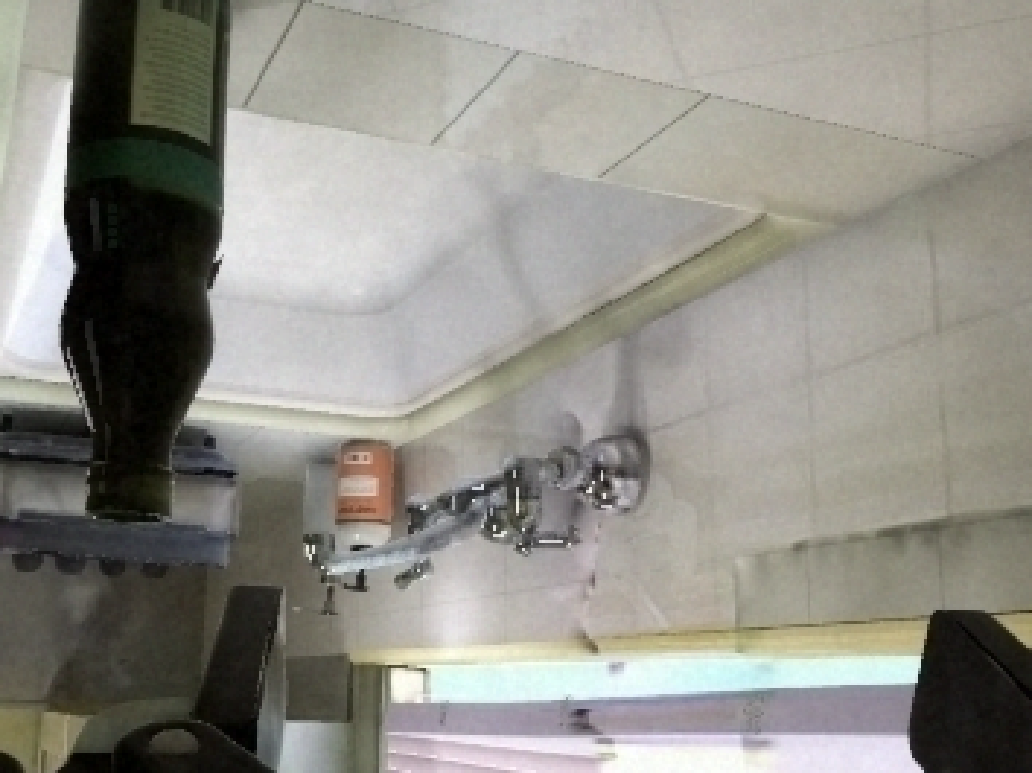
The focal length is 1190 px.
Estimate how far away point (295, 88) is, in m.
0.614
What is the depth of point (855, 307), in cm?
75.5
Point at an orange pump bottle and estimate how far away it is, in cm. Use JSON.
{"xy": [371, 506], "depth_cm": 143.3}
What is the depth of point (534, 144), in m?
0.668
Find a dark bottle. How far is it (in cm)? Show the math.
Location: (153, 94)
Endpoints: (67, 231), (221, 237)
Apparent size = √((221 - 67)² + (237 - 231)²) = 154 px
True size ≈ 6.2 cm
Depth = focal length · true size / apparent size = 1190 · 6.2 / 154 = 47.9 cm
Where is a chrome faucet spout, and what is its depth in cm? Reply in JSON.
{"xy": [435, 538], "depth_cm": 102.3}
